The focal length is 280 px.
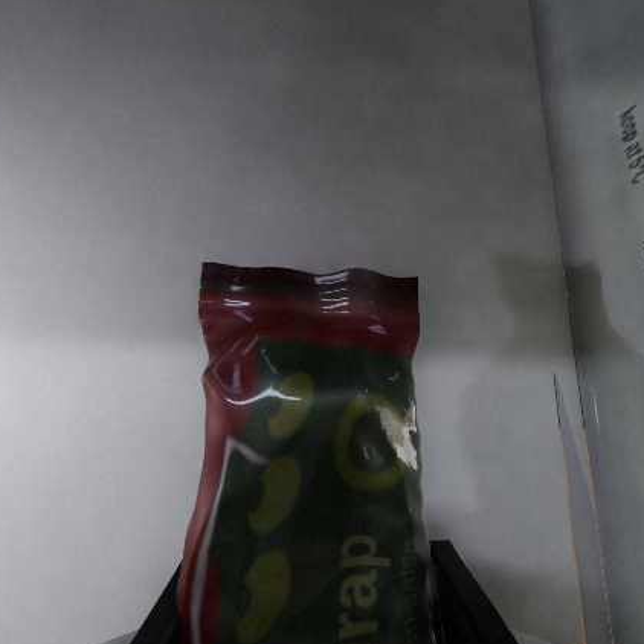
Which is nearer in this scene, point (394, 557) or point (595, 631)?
point (394, 557)

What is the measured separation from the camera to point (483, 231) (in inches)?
5.58

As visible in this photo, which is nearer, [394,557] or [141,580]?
[394,557]

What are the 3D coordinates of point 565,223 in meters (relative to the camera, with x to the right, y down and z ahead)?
(0.124, -0.050, 0.142)

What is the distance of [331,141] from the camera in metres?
0.150

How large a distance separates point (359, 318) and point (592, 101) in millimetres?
169

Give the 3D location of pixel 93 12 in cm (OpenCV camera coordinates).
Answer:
(-13.4, -18.1, 16.3)

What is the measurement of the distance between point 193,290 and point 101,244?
52mm

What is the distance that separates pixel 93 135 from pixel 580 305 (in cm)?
26.2

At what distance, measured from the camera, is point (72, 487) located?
113 millimetres

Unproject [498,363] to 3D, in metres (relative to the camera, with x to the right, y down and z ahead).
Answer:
(0.082, 0.020, 0.128)

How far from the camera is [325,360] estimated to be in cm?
7.4

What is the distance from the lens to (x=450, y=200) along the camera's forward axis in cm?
14.5

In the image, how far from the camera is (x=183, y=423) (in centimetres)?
12.0

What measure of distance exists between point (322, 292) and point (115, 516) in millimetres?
127

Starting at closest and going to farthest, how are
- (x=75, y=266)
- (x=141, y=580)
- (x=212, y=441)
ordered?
(x=212, y=441) → (x=141, y=580) → (x=75, y=266)

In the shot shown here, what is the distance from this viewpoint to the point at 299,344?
74 mm

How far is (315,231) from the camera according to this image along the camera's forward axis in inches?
5.48

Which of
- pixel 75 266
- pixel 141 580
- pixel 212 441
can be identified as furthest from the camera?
pixel 75 266

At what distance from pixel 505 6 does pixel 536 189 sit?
0.125m

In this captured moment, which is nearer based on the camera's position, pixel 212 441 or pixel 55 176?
pixel 212 441

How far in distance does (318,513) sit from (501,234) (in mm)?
150

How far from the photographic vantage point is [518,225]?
5.63 inches
